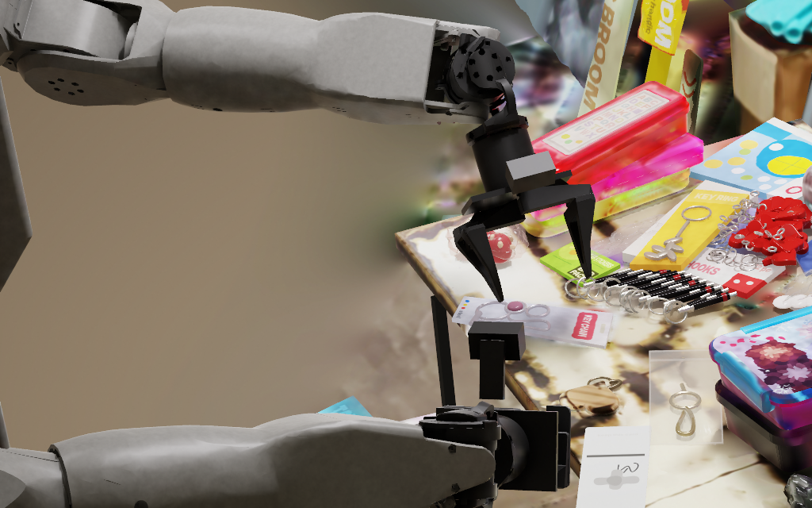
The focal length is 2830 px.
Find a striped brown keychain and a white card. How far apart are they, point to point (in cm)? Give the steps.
Striped brown keychain: at (604, 399), depth ≈ 267.9 cm
White card: at (603, 482), depth ≈ 256.9 cm
Gap in the image plane ≈ 7.0 cm
Depth gap = 267.9 - 256.9 = 11.0 cm
Straight-line distance = √(gap in the image plane² + depth gap²) = √(7.0² + 11.0²) = 13.0 cm
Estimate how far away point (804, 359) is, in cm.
253.5
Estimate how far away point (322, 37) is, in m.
2.778
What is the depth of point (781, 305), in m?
2.787
